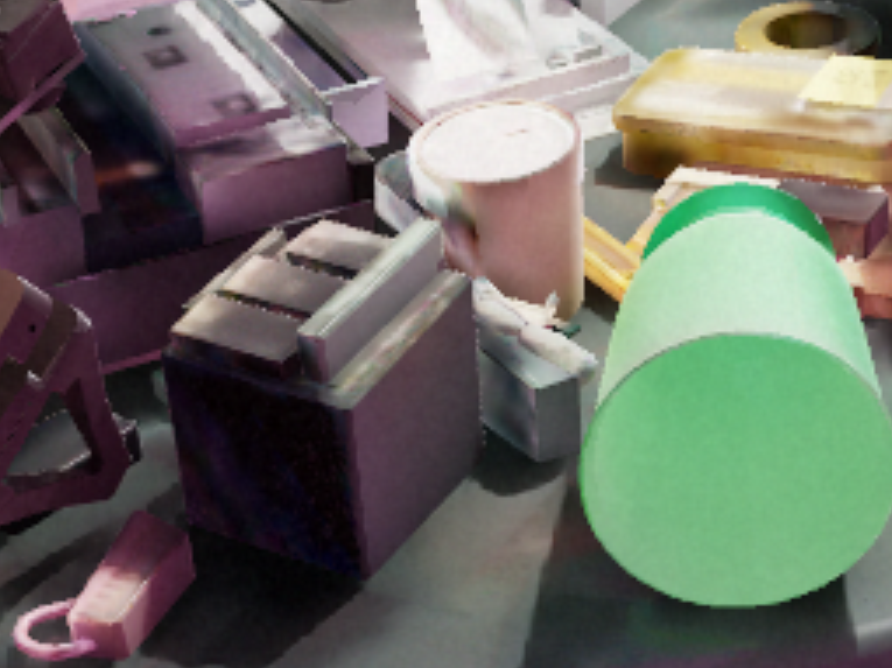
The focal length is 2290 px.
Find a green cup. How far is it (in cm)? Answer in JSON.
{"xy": [771, 344], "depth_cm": 69.7}
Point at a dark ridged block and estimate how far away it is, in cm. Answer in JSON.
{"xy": [369, 347], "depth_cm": 63.4}
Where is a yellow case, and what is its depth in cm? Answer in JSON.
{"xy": [858, 99], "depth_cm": 79.4}
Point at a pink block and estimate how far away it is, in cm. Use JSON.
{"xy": [138, 599], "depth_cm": 62.9}
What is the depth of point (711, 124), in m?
0.806
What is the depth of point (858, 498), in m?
0.614
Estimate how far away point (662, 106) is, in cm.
82.4
